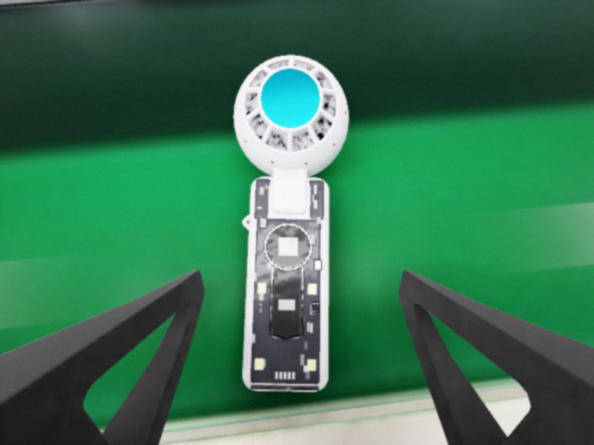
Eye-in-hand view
The white handheld fan at (x=290, y=98) is how far from the camera?
A) 51.6 centimeters
B) 11.3 centimeters
C) 24.2 centimeters
B
i need the depth for the spot at pixel (x=115, y=341)
A) 6.1 centimeters
B) 1.4 centimeters
C) 3.0 centimeters
D) 0.7 centimeters
A
Is it the case that the spot at pixel (x=437, y=296) lies farther from the camera than the spot at pixel (x=104, y=322)?
A) Yes
B) No
A
From the camera's point of view, which is nearer: the spot at pixel (x=412, y=407) or the spot at pixel (x=439, y=289)?
A) the spot at pixel (x=412, y=407)
B) the spot at pixel (x=439, y=289)
B
Along the viewing direction, how far away is the spot at pixel (x=128, y=419)?
A) 24.9 centimeters
B) 44.8 centimeters
C) 7.7 centimeters
D) 13.9 centimeters
C
distance camera the spot at pixel (x=308, y=133)
A) 105.5 centimeters
B) 51.2 centimeters
C) 24.9 centimeters
D) 12.1 centimeters
D
Checking: how far is the white handheld fan at (x=290, y=98) from the spot at pixel (x=412, y=407)?
A) 9.3 centimeters
B) 17.6 centimeters
C) 4.9 centimeters
B
